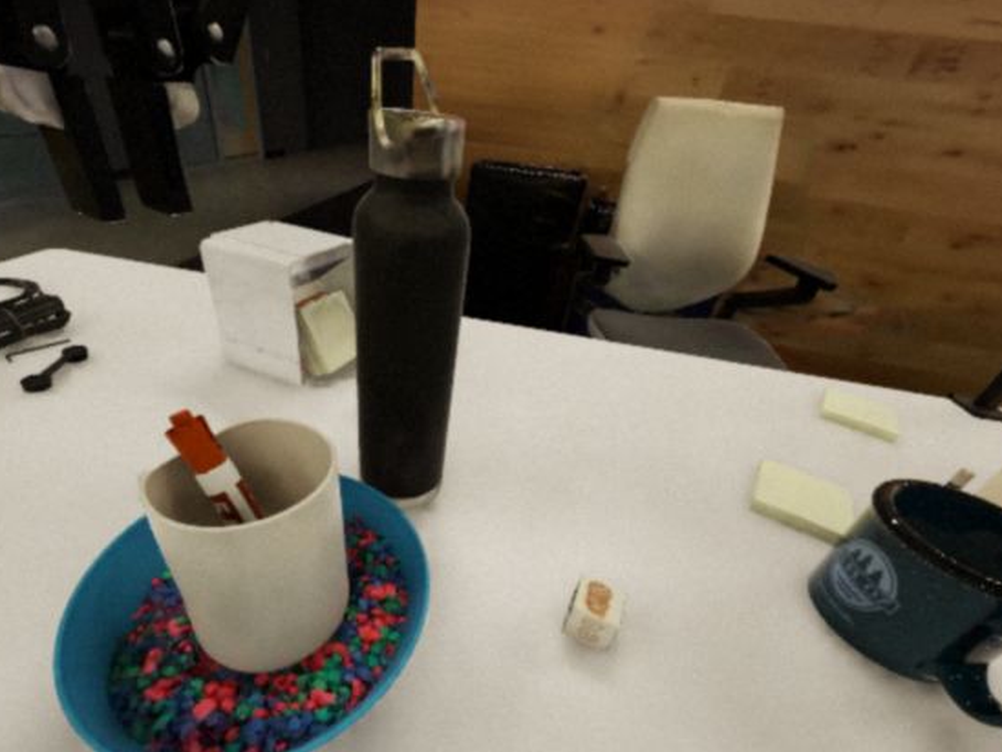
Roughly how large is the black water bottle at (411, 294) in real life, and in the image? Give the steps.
Actual span ≈ 23.5 cm
Opposite edges: (411, 179), (411, 508)
Apparent span = 508 - 179 = 329 px
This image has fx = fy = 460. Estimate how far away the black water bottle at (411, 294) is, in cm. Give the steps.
Depth = focal length * actual span / apparent span = 460 * 23.5 / 329 = 32.9 cm
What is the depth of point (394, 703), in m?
0.260
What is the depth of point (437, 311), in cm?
28.2
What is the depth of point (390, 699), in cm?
26.2
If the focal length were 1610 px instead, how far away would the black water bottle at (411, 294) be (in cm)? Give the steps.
Depth = focal length * actual span / apparent span = 1610 * 23.5 / 329 = 115.0 cm
